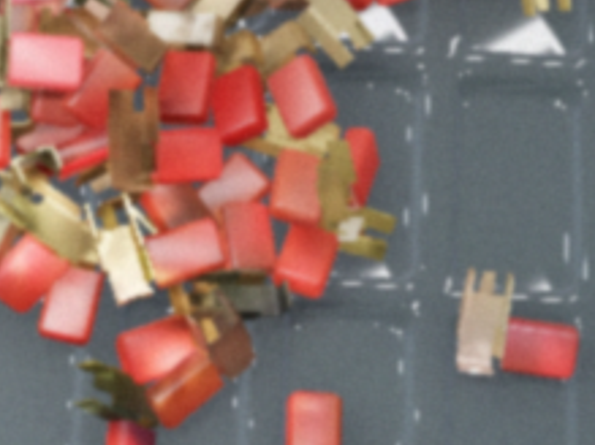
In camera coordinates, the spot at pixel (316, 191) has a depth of 69.2 cm.
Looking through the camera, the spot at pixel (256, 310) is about 68.4 cm away.
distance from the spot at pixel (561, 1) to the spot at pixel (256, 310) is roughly 7.6 cm
